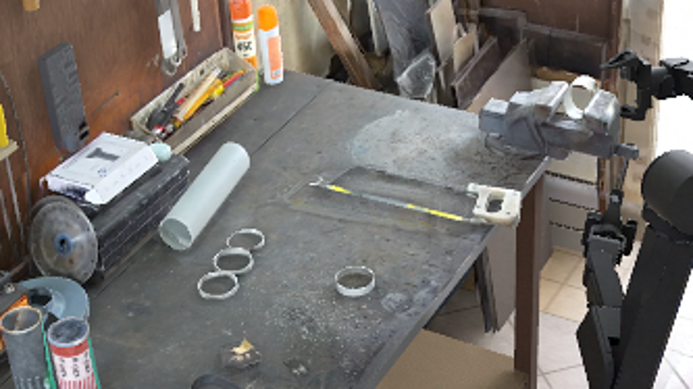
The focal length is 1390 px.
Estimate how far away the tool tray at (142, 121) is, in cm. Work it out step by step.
Actual size ≈ 12.1 cm
Opposite edges: (179, 81), (212, 124)
Apparent size = sqrt((212 - 179)^2 + (124 - 81)^2) = 54 px
Distance = focal length * actual size / apparent size = 1390 * 12.1 / 54 = 311.5 cm
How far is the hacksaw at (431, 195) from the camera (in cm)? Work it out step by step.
Actual size ≈ 42.0 cm
Opposite edges: (330, 177), (520, 212)
Apparent size = sqrt((520 - 330)^2 + (212 - 177)^2) = 193 px
Distance = focal length * actual size / apparent size = 1390 * 42.0 / 193 = 302.5 cm
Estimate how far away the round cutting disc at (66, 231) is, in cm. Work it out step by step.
Actual size ≈ 14.7 cm
Opposite edges: (56, 276), (73, 205)
Apparent size = sqrt((73 - 56)^2 + (276 - 205)^2) = 73 px
Distance = focal length * actual size / apparent size = 1390 * 14.7 / 73 = 279.9 cm
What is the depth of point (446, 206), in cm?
285.3
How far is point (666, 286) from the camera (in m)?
2.43
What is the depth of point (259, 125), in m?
3.17
